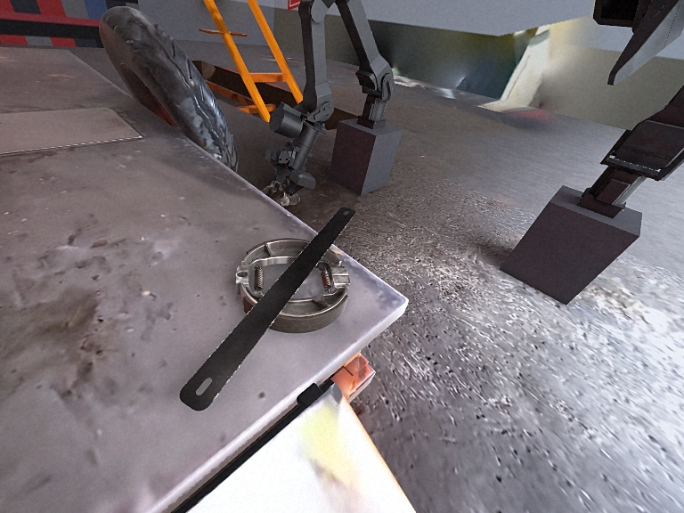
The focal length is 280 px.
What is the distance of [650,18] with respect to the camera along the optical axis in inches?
8.67

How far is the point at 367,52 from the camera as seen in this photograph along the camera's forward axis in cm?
69.5

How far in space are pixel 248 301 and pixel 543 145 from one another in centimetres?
211.3

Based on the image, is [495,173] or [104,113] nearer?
[104,113]

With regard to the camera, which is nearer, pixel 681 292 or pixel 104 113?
pixel 104 113

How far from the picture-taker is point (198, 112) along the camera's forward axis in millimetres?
523

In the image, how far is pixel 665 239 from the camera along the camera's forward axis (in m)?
1.052

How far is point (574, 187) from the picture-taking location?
4.300ft

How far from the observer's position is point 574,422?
464 mm

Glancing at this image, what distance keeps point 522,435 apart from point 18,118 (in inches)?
40.37

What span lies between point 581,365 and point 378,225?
47.9 cm

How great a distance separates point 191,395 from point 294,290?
119mm

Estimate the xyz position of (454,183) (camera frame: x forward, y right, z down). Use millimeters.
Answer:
(1120, 399, -270)

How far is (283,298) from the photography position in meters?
0.251

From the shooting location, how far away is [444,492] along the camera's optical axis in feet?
1.153

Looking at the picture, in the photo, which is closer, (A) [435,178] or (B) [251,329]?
(B) [251,329]

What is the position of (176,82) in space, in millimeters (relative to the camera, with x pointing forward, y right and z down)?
(488, -312, -324)
